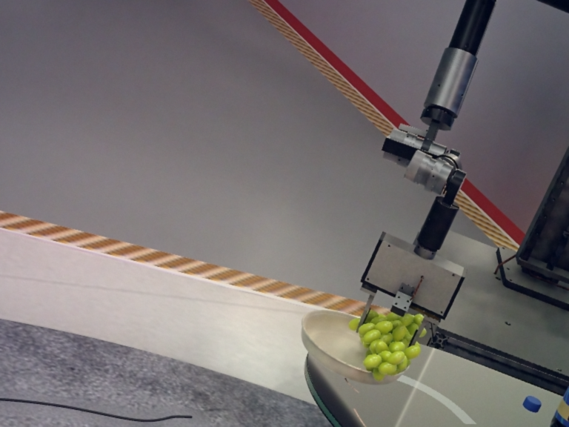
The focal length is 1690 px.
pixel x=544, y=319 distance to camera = 11.1 feet
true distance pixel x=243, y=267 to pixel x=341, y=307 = 0.8 feet
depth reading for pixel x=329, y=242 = 14.5 feet
